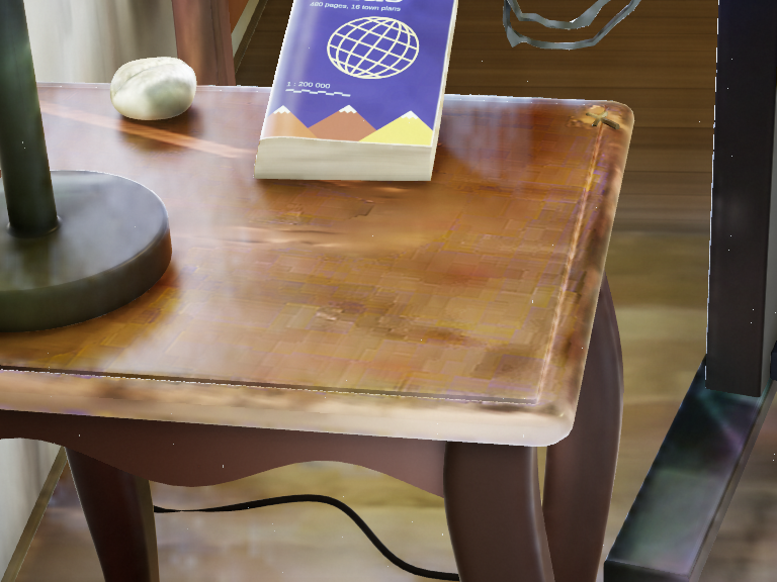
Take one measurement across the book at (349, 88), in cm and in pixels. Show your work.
Actual span ≈ 10.4 cm
Endpoints: (272, 88), (444, 90)
Apparent span = √((444 − 272)² + (90 − 88)²) = 172 px
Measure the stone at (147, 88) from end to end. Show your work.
Actual span ≈ 5.4 cm
Endpoints: (110, 88), (196, 88)
Apparent span = 196 − 110 = 86 px
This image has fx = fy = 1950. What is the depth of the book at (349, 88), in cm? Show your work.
Depth = focal length × actual span / apparent span = 1950 × 10.4 / 172 = 117.9 cm
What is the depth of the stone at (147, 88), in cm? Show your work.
Depth = focal length × actual span / apparent span = 1950 × 5.4 / 86 = 122.4 cm
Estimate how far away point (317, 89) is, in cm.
116.9
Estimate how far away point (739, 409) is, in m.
1.691
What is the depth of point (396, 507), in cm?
173.6
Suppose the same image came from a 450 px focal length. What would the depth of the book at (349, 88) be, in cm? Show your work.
Depth = focal length × actual span / apparent span = 450 × 10.4 / 172 = 27.2 cm
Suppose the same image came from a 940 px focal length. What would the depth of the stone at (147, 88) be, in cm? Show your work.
Depth = focal length × actual span / apparent span = 940 × 5.4 / 86 = 59.0 cm
